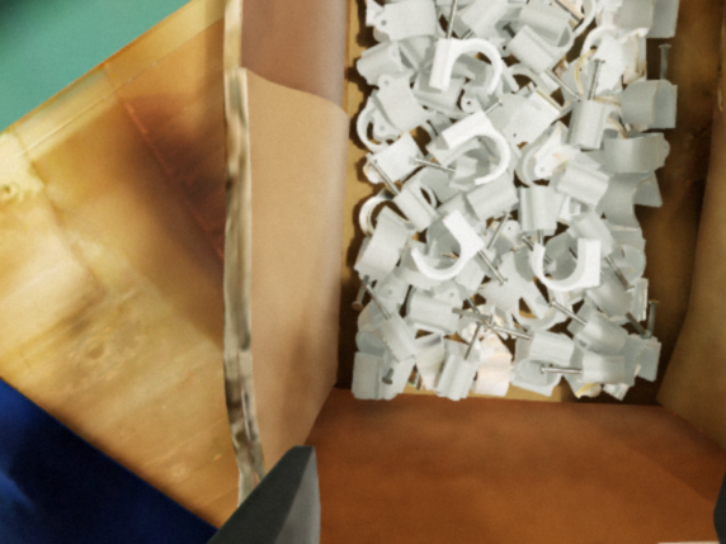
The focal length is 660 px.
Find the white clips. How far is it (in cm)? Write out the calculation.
Position in the image: (521, 23)
Edges: (366, 161), (655, 169)
Size in the image = sqrt((655 - 366)^2 + (169 - 161)^2) = 289 px
Real size: about 10.2 cm
Depth = focal length * real size / size in the image = 660 * 10.2 / 289 = 23.3 cm
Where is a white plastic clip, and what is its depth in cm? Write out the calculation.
Position in the image: (457, 228)
Edges: (437, 280), (483, 243)
Size in the image = sqrt((483 - 437)^2 + (280 - 243)^2) = 59 px
Real size: about 2.0 cm
Depth = focal length * real size / size in the image = 660 * 2.0 / 59 = 22.4 cm
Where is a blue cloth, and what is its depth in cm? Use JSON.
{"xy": [51, 506], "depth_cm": 26.9}
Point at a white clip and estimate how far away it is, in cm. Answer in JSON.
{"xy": [471, 128], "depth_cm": 21.8}
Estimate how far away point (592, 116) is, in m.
0.228
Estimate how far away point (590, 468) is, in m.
0.205
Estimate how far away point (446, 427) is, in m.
0.234
